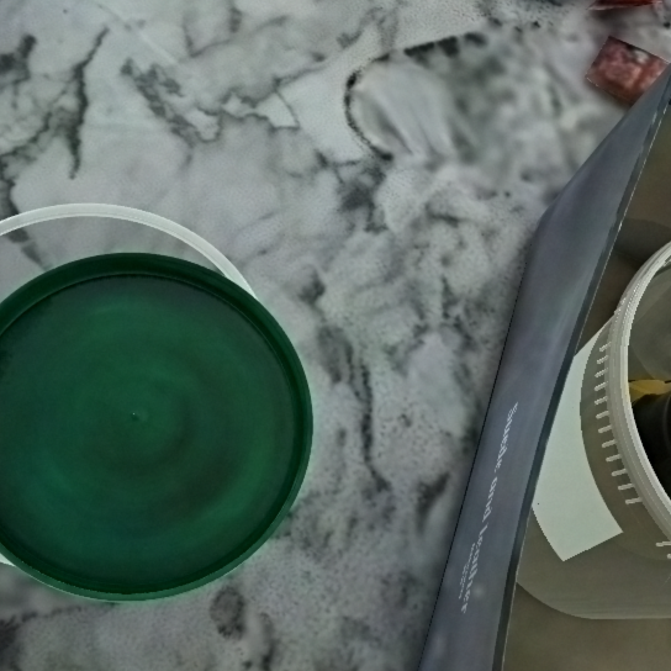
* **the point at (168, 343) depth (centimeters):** 23.0
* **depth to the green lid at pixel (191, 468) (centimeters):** 21.9
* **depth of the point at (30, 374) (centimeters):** 22.0
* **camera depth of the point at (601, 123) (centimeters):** 45.2
